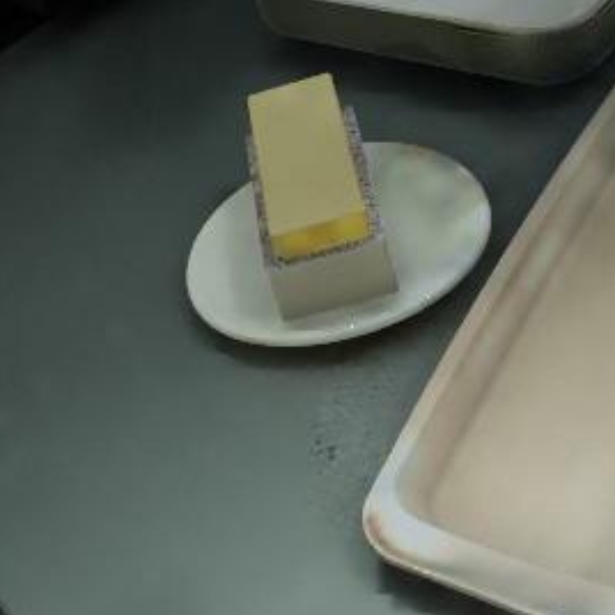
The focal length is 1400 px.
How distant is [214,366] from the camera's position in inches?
17.26

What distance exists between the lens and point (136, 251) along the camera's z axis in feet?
1.625

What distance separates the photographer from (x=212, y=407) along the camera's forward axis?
425 millimetres

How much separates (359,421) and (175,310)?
0.295 ft

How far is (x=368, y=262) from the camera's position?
1.378 ft

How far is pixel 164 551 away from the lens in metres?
0.386

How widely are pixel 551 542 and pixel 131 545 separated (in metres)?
0.117

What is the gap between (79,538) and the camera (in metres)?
0.398

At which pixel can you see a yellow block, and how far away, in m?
(320, 159), 0.434 m

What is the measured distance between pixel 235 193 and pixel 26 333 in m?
0.087

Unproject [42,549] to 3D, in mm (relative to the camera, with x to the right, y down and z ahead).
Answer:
(-77, 70, 398)

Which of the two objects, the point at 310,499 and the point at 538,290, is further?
the point at 538,290

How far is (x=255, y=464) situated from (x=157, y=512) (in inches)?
1.24

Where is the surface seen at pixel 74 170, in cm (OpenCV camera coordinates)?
(-9.1, -5.4, 54.6)

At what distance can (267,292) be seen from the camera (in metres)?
0.452

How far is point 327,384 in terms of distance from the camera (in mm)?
418
